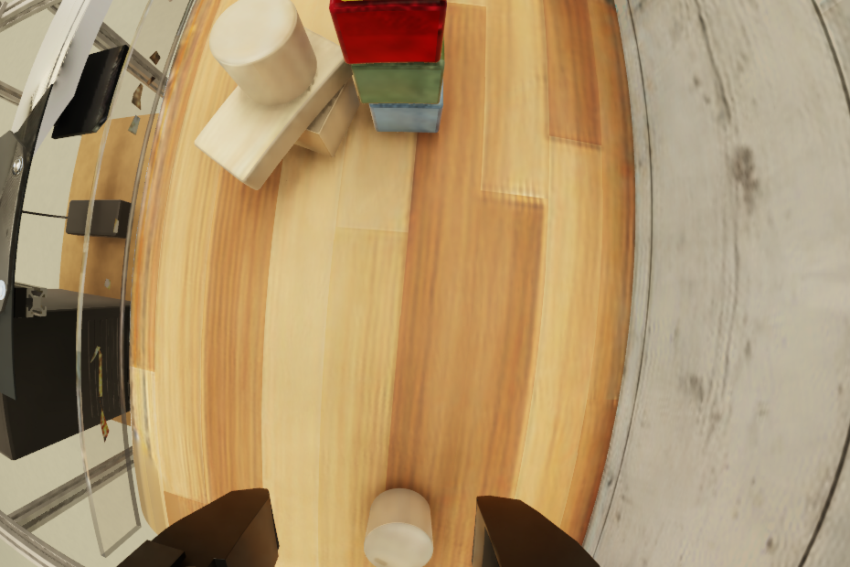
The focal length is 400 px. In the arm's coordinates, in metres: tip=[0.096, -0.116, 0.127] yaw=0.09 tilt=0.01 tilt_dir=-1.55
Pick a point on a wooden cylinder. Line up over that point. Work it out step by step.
Wooden cylinder: at (400, 512)
Going straight down, the gripper lands at: (389, 431)
Offset right in the picture ≈ 0.005 m
Offset up in the picture ≈ -0.029 m
Picture right, in the arm's axes = (cos(yaw), sin(yaw)) = (cos(0.09), sin(0.09)) = (0.996, 0.090)
Picture up, in the arm's axes = (-sin(yaw), cos(yaw)) = (-0.090, 0.996)
Move = offset right · picture right + offset up · picture up = 0.005 · (0.996, 0.090) + (-0.029) · (-0.090, 0.996) = (0.008, -0.028) m
Goal = tip + move = (0.096, -0.116) + (0.008, -0.028) = (0.104, -0.144) m
Length of the move = √(0.008² + (-0.028)²) = 0.029 m
Lined up already (within 0.02 m)? 0.029 ≥ 0.02, so no
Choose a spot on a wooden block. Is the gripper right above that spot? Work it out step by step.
Wooden block: at (339, 107)
Going straight down, the gripper lands at: (389, 431)
Offset right in the picture ≈ -0.018 m
Offset up in the picture ≈ 0.135 m
Picture right, in the arm's axes = (cos(yaw), sin(yaw)) = (cos(0.09), sin(0.09)) = (0.996, 0.090)
Picture up, in the arm's axes = (-sin(yaw), cos(yaw)) = (-0.090, 0.996)
Move = offset right · picture right + offset up · picture up = -0.018 · (0.996, 0.090) + 0.135 · (-0.090, 0.996) = (-0.030, 0.133) m
Goal = tip + move = (0.096, -0.116) + (-0.030, 0.133) = (0.066, 0.017) m
Length of the move = √((-0.030)² + 0.133²) = 0.136 m
Lined up (within 0.02 m)? 0.136 ≥ 0.02, so no
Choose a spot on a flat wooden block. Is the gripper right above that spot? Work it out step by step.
Flat wooden block: at (260, 131)
Going straight down, the gripper lands at: (389, 431)
Offset right in the picture ≈ -0.042 m
Offset up in the picture ≈ 0.117 m
Picture right, in the arm's axes = (cos(yaw), sin(yaw)) = (cos(0.09), sin(0.09)) = (0.996, 0.090)
Picture up, in the arm's axes = (-sin(yaw), cos(yaw)) = (-0.090, 0.996)
Move = offset right · picture right + offset up · picture up = -0.042 · (0.996, 0.090) + 0.117 · (-0.090, 0.996) = (-0.052, 0.113) m
Goal = tip + move = (0.096, -0.116) + (-0.052, 0.113) = (0.044, -0.003) m
Length of the move = √((-0.052)² + 0.113²) = 0.124 m
Lined up (within 0.02 m)? 0.124 ≥ 0.02, so no
